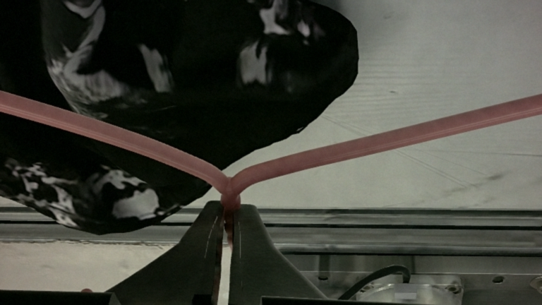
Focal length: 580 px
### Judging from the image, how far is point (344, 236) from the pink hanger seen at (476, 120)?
307 mm

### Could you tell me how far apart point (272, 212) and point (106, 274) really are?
160 mm

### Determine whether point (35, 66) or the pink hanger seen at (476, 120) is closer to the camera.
the pink hanger seen at (476, 120)

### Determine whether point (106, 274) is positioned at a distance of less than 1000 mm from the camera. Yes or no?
yes

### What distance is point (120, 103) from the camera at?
252 mm

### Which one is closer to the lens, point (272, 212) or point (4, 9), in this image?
point (4, 9)

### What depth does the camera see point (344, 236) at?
416 mm

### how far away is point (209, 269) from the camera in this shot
98 mm

